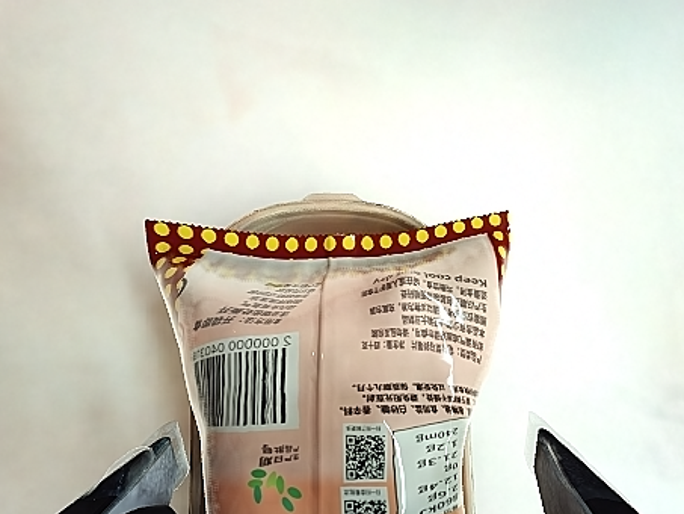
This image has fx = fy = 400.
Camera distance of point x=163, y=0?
Somewhere near 25 cm.

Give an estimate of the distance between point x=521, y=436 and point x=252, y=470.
~17 cm

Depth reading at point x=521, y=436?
About 21 cm from the camera.

